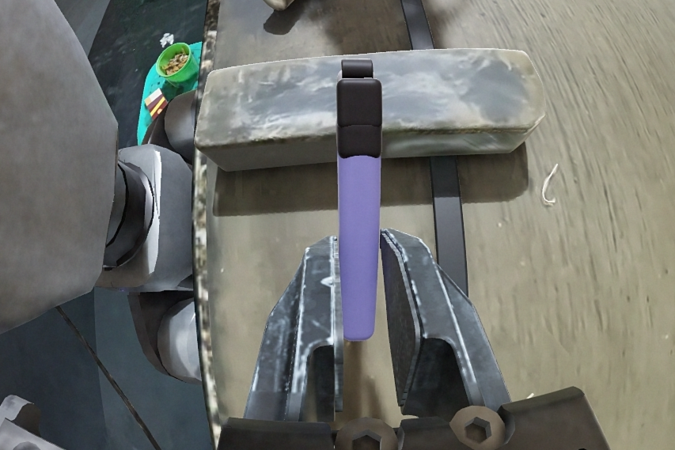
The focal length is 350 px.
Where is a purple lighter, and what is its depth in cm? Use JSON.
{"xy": [364, 226], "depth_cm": 9.0}
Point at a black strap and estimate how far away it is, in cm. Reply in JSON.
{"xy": [445, 170], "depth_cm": 18.4}
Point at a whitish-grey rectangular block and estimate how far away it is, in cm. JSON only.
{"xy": [268, 98], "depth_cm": 17.3}
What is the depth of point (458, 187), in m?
0.180
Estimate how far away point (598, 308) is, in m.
0.148
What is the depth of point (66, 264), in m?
0.146
